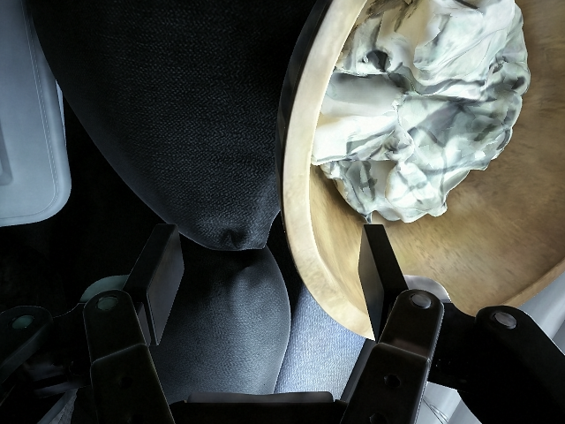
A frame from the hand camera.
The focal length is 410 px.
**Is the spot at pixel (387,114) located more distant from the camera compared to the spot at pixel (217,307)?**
Nope.

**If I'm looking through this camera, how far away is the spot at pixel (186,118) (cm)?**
32.4 cm.

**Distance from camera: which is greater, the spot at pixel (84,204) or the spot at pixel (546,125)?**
The spot at pixel (84,204).

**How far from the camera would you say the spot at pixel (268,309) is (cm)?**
39.1 cm.

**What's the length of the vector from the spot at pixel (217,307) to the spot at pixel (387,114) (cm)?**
23.7 cm.

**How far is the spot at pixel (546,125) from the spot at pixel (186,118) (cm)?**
30.5 cm.

